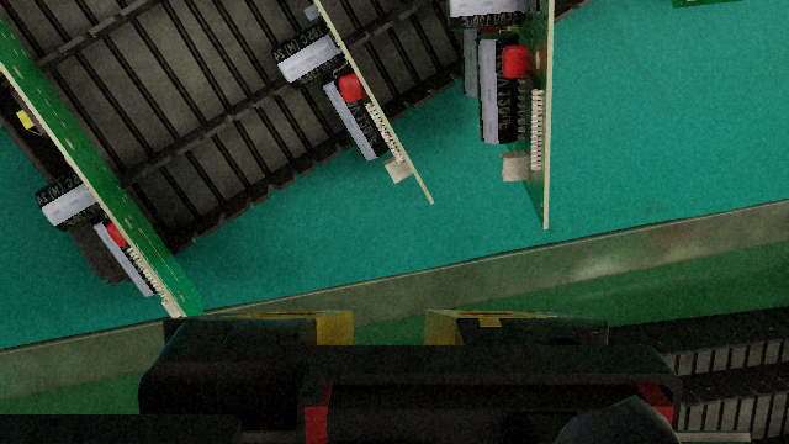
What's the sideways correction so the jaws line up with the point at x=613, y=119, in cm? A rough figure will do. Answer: 12 centimetres right.
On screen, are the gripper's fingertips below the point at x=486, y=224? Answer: Yes.
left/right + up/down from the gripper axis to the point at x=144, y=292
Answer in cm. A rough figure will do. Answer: 11 centimetres left, then 4 centimetres down.
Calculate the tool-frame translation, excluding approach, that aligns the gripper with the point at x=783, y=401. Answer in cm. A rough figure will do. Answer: 27 centimetres right, then 17 centimetres down.
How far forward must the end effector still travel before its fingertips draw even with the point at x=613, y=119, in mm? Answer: 215 millimetres.
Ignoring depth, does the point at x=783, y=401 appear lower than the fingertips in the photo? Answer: Yes.
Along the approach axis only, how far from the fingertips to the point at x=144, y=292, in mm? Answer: 121 millimetres.
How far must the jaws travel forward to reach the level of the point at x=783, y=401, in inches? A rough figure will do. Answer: 10 inches.
